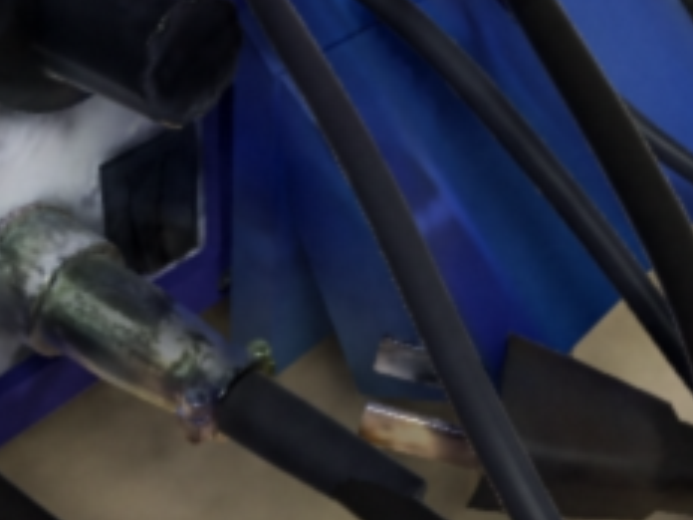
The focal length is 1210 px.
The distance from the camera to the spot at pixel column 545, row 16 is 14.3 cm.
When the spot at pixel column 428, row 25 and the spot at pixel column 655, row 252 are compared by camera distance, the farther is the spot at pixel column 428, row 25.
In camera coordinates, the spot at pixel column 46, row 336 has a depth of 14.3 cm.
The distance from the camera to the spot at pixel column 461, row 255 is 15.7 cm.
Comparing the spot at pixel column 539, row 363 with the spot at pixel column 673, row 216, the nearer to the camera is the spot at pixel column 673, row 216.
